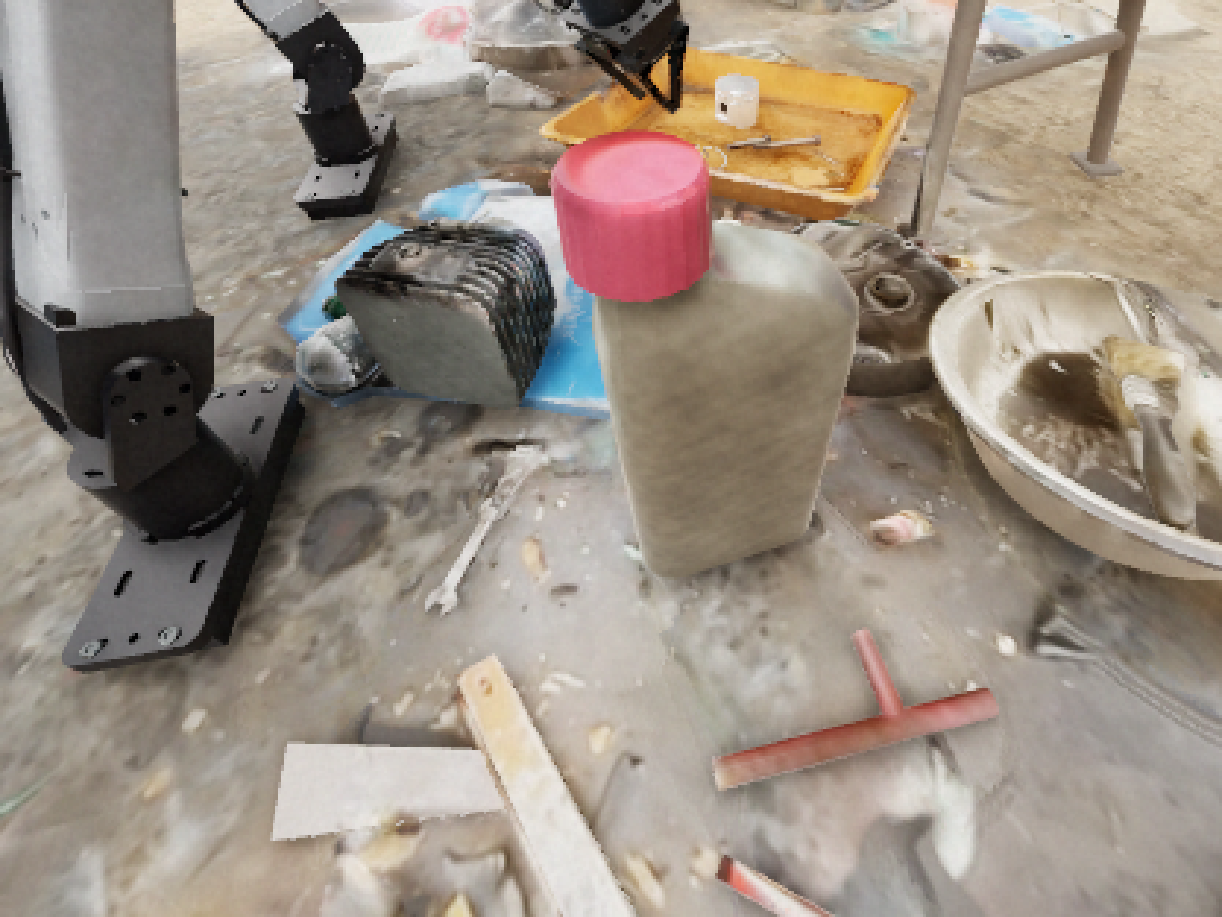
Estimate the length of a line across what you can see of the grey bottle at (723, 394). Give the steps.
Real size ≈ 10.4 cm
Opposite edges: (612, 419), (849, 367)
Size in the image = sqrt((849 - 612)^2 + (419 - 367)^2) = 243 px
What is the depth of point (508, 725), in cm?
31.8
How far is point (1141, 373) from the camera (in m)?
0.43
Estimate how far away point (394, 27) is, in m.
1.01
